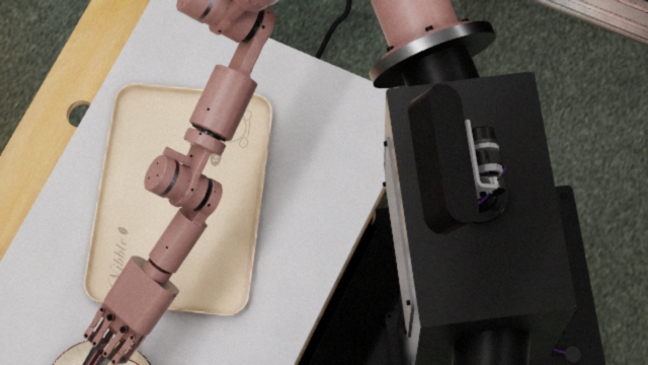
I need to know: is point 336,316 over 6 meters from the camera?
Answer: nope
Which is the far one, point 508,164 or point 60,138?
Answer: point 60,138
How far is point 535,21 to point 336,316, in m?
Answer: 0.90
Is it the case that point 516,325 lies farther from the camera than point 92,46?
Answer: nope
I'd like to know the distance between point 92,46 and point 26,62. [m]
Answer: 0.69
